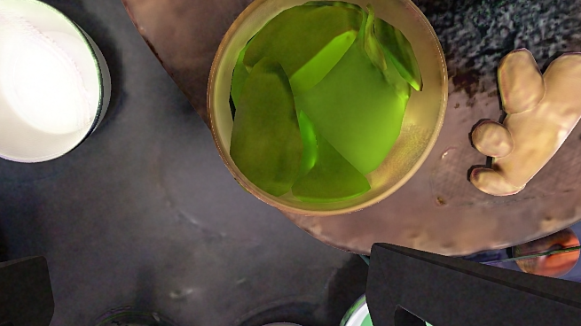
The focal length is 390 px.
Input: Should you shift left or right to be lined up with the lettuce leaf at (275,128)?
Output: right
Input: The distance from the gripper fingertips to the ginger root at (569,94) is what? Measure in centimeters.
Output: 24.0
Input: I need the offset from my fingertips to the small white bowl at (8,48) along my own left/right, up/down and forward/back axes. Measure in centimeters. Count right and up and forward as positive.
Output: (-17.0, 4.7, 24.2)
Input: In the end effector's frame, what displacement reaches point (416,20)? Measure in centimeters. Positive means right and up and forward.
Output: (8.9, 5.9, 11.8)
